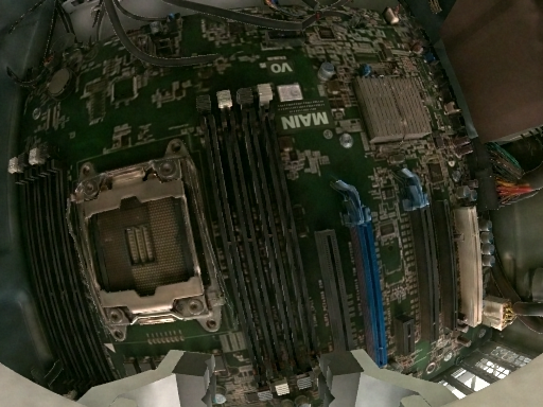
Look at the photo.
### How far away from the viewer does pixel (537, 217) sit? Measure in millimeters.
110 millimeters.

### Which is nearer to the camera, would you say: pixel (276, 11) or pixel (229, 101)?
Pixel (229, 101).

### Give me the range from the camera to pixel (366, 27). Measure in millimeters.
152 millimeters.

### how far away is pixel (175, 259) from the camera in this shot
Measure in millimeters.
123 millimeters.

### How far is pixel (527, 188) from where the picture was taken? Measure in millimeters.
106 millimeters.

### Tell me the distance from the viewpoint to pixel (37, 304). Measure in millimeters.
111 millimeters.

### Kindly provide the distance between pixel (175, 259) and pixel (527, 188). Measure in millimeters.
212 millimeters.

